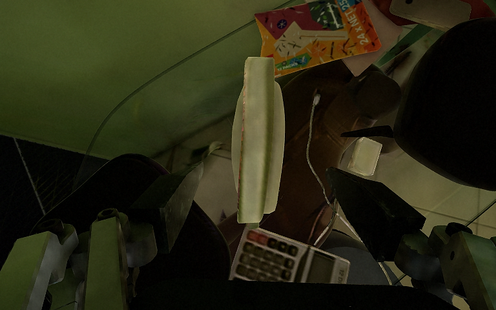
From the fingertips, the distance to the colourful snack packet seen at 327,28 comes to 40.3 centimeters.
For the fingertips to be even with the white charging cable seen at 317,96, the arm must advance 28.3 centimeters.
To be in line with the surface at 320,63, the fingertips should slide 12.6 centimeters to the right.
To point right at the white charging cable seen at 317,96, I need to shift 11.7 centimeters to the right and 2.5 centimeters up.
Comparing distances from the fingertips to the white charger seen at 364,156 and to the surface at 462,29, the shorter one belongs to the white charger seen at 364,156.
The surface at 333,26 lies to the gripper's right.
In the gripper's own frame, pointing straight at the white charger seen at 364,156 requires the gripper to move down.
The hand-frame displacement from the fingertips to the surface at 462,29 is 32.3 centimeters to the right, 13.0 centimeters up and 25.1 centimeters forward.
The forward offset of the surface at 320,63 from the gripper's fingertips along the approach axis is 31.3 centimeters.
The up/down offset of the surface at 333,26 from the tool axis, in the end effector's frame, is 15.6 centimeters up.
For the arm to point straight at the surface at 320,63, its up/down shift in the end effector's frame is 8.5 centimeters up.
